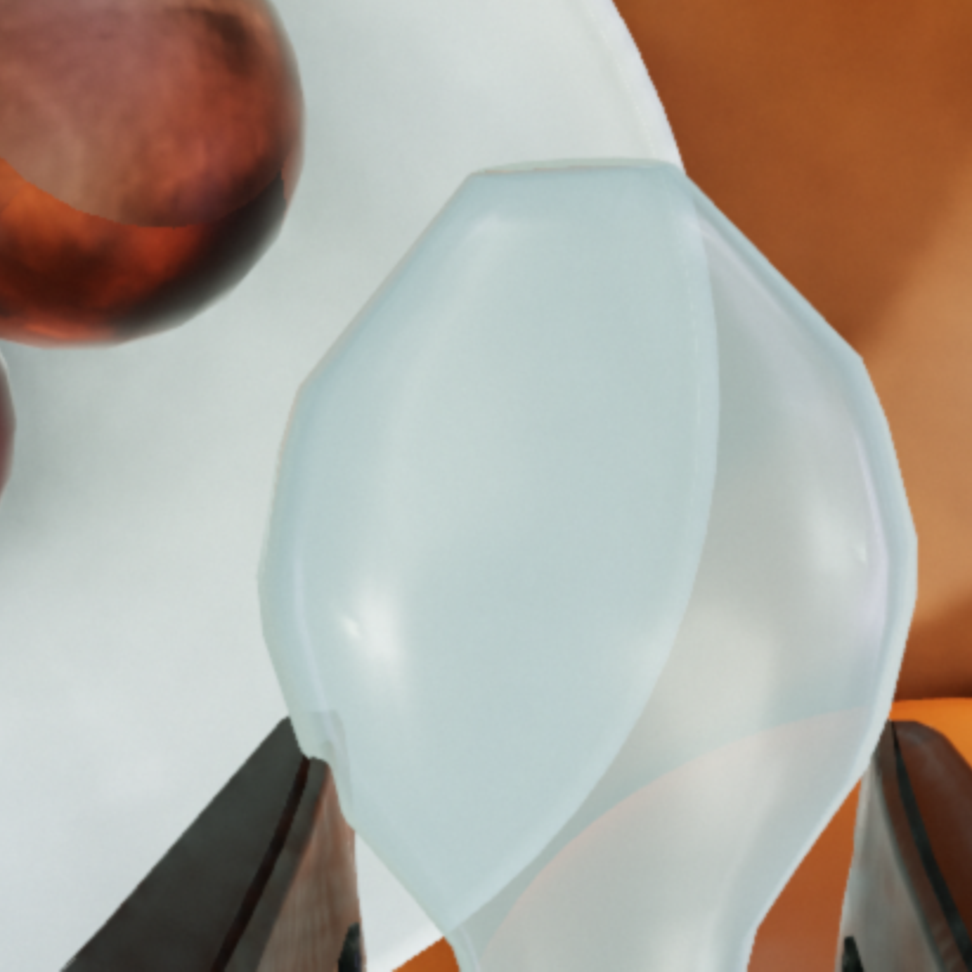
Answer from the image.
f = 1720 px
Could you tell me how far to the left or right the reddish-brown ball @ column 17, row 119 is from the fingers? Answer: 5.1 cm to the left
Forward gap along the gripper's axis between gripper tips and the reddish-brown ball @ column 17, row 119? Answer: 6.7 cm
